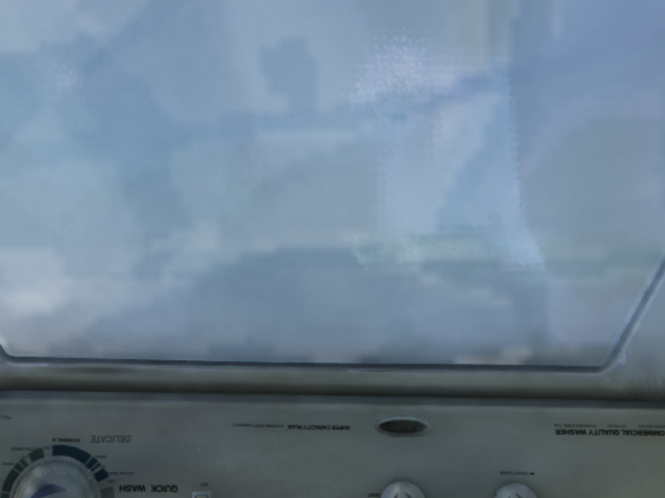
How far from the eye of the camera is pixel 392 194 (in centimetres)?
52.2

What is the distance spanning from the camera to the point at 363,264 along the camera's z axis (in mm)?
580

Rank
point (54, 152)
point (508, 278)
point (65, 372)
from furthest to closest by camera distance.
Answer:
point (65, 372), point (508, 278), point (54, 152)

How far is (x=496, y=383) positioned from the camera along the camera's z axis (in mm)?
724

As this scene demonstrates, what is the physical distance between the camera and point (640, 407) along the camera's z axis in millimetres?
722

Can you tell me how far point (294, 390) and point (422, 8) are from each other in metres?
0.409

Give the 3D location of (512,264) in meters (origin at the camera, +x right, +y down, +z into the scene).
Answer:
(0.126, 0.011, 0.581)

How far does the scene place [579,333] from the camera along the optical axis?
662 mm

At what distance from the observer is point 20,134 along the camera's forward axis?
49.1 centimetres

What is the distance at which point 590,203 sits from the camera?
1.738ft

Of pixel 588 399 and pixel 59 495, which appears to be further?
pixel 588 399

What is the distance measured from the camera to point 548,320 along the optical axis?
0.644 meters

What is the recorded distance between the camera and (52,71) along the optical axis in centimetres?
45.2

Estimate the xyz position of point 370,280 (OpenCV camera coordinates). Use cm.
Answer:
(2.7, 2.3, 59.6)

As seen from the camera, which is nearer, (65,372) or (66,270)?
(66,270)

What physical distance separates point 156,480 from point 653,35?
1.690 feet

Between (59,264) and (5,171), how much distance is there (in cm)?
9.5

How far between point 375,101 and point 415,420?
13.51 inches

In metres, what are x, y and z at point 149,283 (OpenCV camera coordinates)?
(-0.132, 0.024, 0.605)

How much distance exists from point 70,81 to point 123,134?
4.4 cm

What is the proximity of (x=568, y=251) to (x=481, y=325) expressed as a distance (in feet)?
0.353

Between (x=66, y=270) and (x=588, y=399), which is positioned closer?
(x=66, y=270)

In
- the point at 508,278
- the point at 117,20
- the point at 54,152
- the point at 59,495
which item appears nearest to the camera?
the point at 117,20
